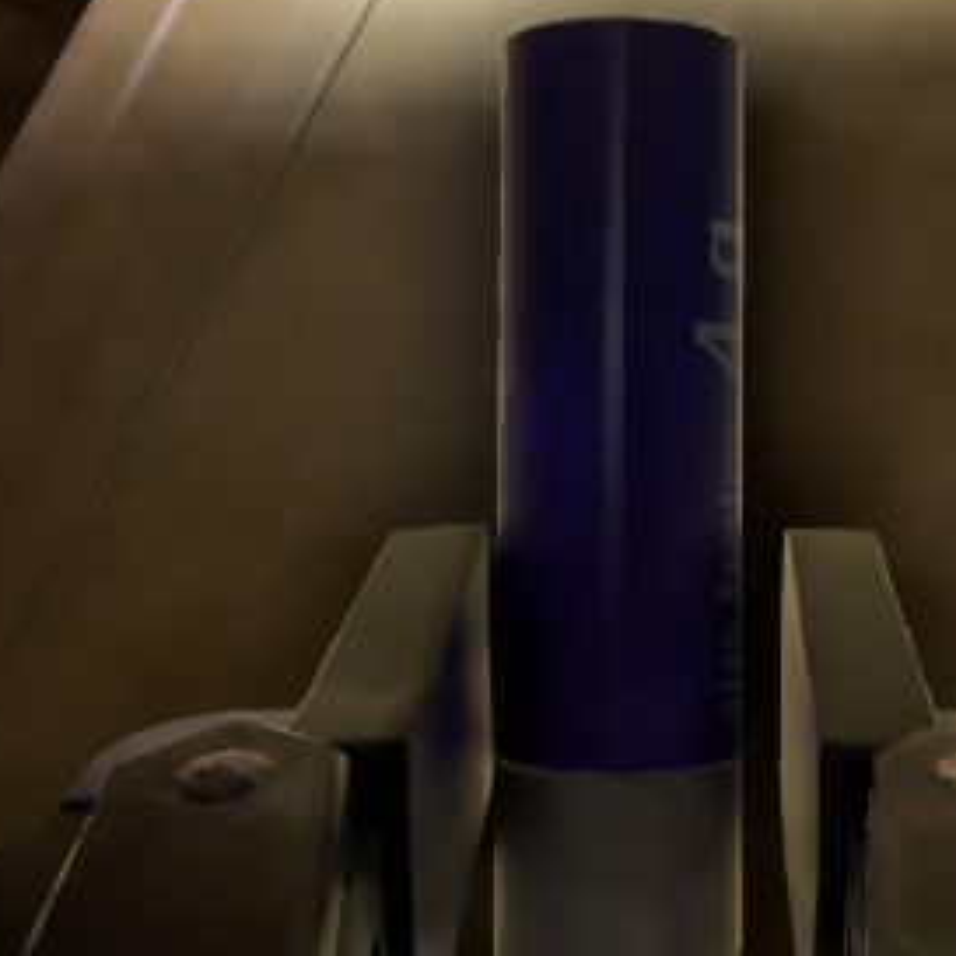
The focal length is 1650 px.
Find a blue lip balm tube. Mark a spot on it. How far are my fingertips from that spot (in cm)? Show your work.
Where the fingertips would meet: at (633, 655), depth ≈ 12.6 cm
Blue lip balm tube: at (614, 281), depth ≈ 11.3 cm
Ahead = object depth - fingertip depth = 11.3 - 12.6 = -1.3 cm
Right of the fingertips ≈ -0.1 cm
Down from the fingertips ≈ -2.8 cm
Total distance = sqrt(ahead^2 + right^2 + down^2) = sqrt((-1.3)^2 + (-0.1)^2 + (-2.8)^2) = 3.1 cm
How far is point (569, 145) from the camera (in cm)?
11.5
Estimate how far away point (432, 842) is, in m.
0.096
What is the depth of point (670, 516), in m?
0.113
